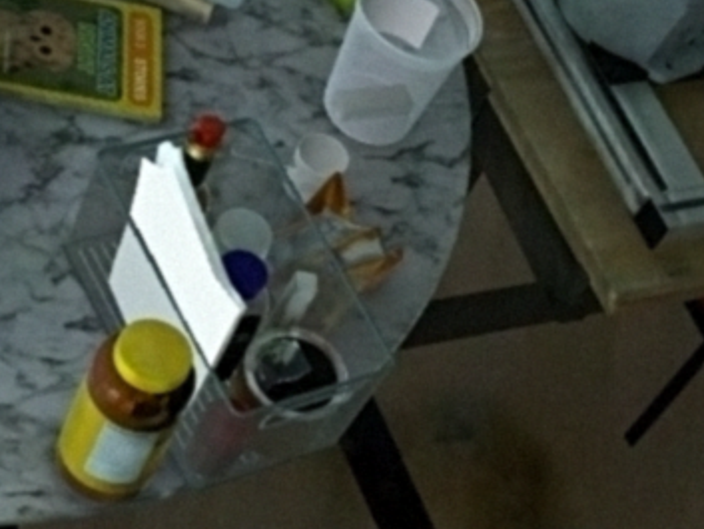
From where the picture was taken, the yellow lidded jar seen at (100,432) is about 1.5 meters away.
The estimated depth of the book seen at (56,34) from the camera is 1.8 meters.
Relative to the camera, the wooden block seen at (190,6) sits at a depth of 1.9 meters.
The depth at the translucent bucket seen at (415,0) is 1.9 meters.
The estimated depth of the surface at (655,118) from the camera is 2.0 meters.
In terms of distance to the camera, between the surface at (52,330) and the surface at (587,106) the larger belongs to the surface at (587,106).
The photo places the white tall package seen at (162,194) at a depth of 1.5 meters.
Of the surface at (523,192) and the surface at (138,402), the one nearer the lens is the surface at (138,402).
